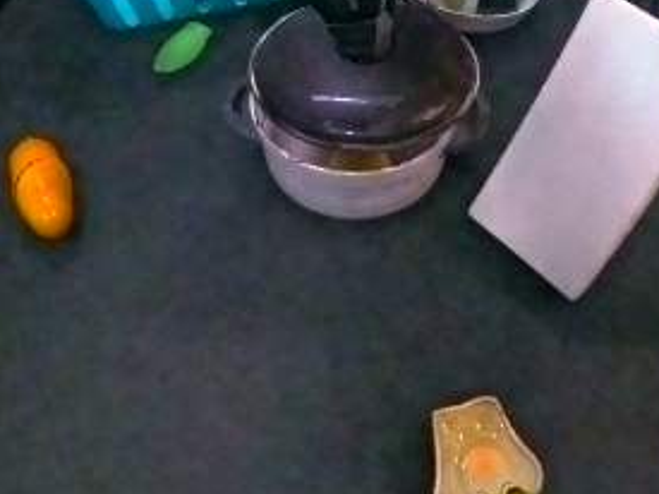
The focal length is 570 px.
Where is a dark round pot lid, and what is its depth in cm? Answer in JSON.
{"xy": [334, 99], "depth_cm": 26.5}
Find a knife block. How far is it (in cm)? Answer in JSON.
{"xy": [597, 185], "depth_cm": 23.3}
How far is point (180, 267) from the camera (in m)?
0.320
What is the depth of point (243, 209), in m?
0.338
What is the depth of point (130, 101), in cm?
40.7
